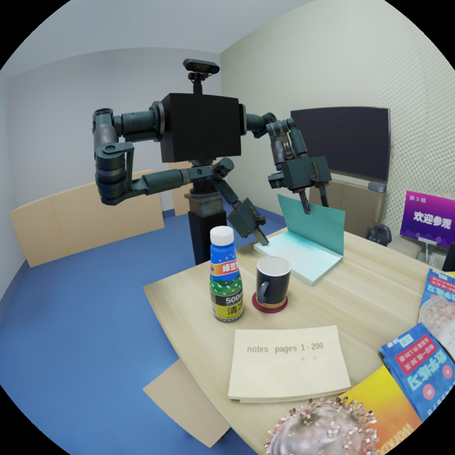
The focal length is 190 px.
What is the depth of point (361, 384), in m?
0.18
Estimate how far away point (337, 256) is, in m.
0.56
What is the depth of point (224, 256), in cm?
32.8
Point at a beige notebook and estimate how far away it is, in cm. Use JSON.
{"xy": [280, 362], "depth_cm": 25.7}
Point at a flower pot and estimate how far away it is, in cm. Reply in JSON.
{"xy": [312, 424], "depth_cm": 9.0}
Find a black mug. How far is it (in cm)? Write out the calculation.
Location: (267, 266)
Edge pixels: (270, 308), (275, 255)
Apparent span = √((275 − 270)² + (308 − 255)²) = 53 px
Physical span ≈ 12.5 cm
Distance from the camera = focal length × physical span ÷ apparent span = 190 × 12.5 ÷ 53 = 44.8 cm
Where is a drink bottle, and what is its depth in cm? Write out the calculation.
Location: (228, 297)
Edge pixels: (209, 283), (241, 280)
Apparent span = √((241 − 209)² + (283 − 280)²) = 32 px
Physical span ≈ 6.5 cm
Distance from the camera = focal length × physical span ÷ apparent span = 190 × 6.5 ÷ 32 = 38.6 cm
